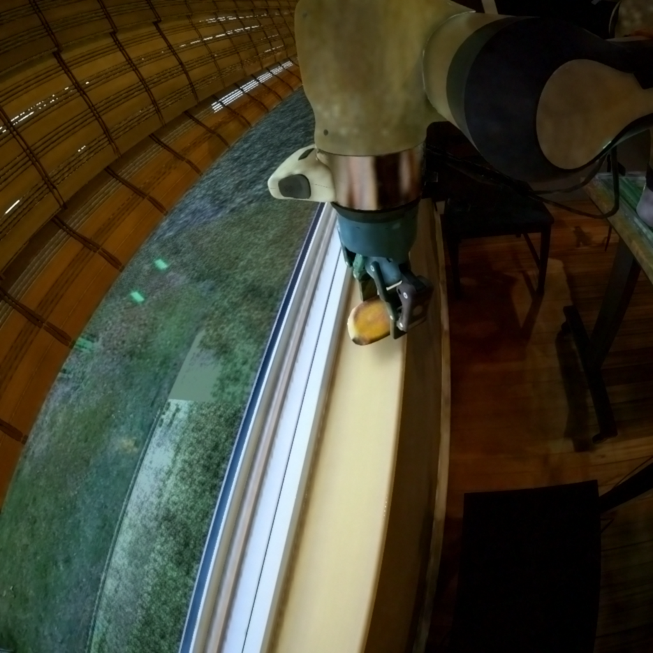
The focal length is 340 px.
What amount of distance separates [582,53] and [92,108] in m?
0.250

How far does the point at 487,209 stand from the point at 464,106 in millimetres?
1407

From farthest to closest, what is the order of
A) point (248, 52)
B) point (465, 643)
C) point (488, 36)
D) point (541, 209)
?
point (541, 209) → point (465, 643) → point (248, 52) → point (488, 36)

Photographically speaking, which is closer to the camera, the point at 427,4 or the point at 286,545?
the point at 427,4

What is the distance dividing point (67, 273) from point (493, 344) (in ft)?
5.151

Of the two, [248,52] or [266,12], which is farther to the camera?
[266,12]

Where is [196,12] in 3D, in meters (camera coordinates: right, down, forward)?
(-0.114, -0.276, 0.189)

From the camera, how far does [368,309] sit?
407 millimetres

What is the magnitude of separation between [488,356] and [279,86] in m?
1.378

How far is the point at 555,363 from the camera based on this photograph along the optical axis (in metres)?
1.229

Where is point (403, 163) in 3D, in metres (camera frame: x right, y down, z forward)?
(0.055, -0.115, 0.215)

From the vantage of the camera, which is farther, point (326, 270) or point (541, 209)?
point (541, 209)

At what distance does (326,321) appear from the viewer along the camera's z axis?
0.452 metres

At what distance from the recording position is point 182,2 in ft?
0.564

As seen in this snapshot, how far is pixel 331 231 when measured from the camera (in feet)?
1.909

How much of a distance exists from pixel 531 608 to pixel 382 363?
27.37 inches

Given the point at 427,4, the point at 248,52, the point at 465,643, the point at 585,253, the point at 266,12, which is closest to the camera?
the point at 427,4

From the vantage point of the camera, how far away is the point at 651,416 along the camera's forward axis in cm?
88.1

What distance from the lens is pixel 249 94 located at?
29.1 cm

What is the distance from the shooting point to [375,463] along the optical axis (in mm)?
325

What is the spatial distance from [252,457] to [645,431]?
1468mm

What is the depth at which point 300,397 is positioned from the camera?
0.389m

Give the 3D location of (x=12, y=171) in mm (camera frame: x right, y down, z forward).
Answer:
(-141, -70, 93)
